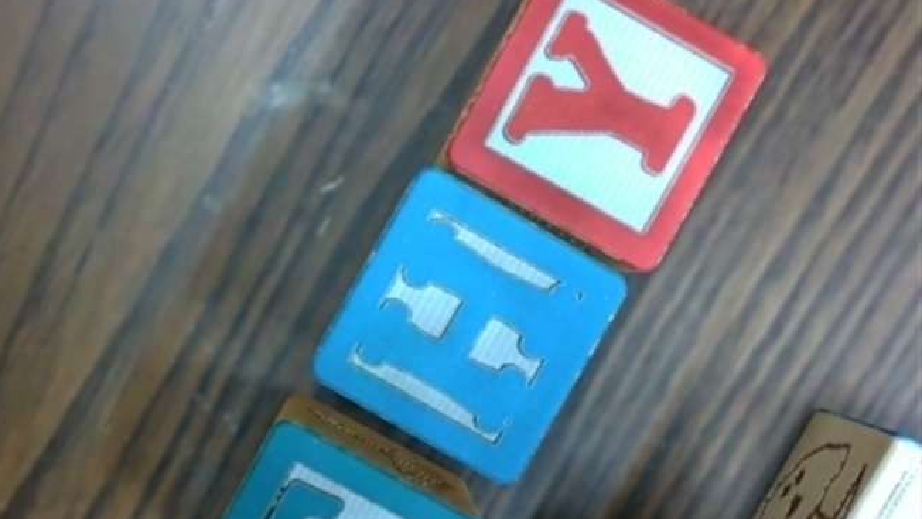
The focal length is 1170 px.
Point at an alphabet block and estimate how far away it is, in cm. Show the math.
Position in the image: (567, 140)
Edge pixels: (495, 52), (708, 173)
Size in the image = sqrt((708 - 495)^2 + (173 - 52)^2) = 245 px
Physical size ≈ 3.0 cm
Depth = focal length * physical size / size in the image = 1170 * 3.0 / 245 = 14.3 cm
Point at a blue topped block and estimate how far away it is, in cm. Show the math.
Position in the image: (436, 330)
Edge pixels: (408, 431), (528, 220)
Size in the image = sqrt((528 - 408)^2 + (431 - 220)^2) = 243 px
Physical size ≈ 3.0 cm
Depth = focal length * physical size / size in the image = 1170 * 3.0 / 243 = 14.4 cm
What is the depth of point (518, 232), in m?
0.143
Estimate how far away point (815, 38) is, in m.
0.172
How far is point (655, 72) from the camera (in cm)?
14.2
